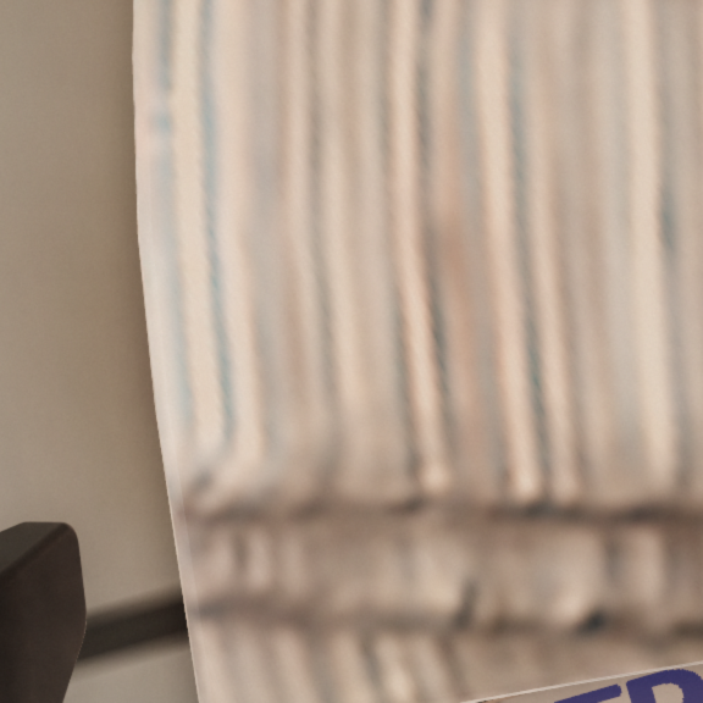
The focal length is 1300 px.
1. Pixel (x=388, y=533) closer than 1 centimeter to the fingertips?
No
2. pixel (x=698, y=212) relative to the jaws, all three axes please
Move the gripper 1.0 centimeters right, 2.8 centimeters up and 2.0 centimeters forward.
